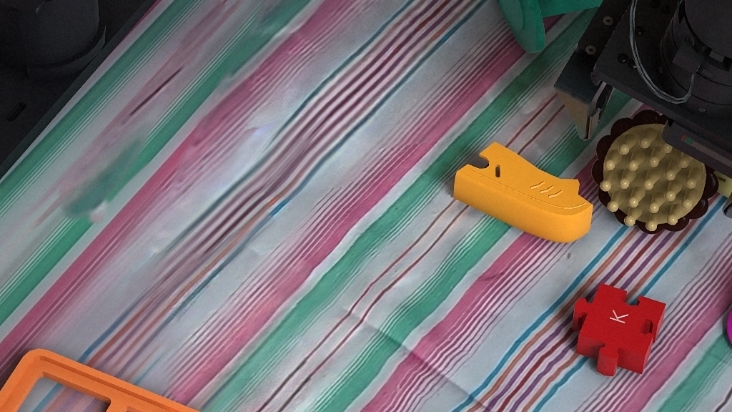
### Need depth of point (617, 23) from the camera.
1.46m

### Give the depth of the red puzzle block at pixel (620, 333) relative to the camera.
1.48m

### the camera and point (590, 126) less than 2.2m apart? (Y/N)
Y

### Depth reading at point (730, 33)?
1.35m

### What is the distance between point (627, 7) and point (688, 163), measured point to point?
0.10m

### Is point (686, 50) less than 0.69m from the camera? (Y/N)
N

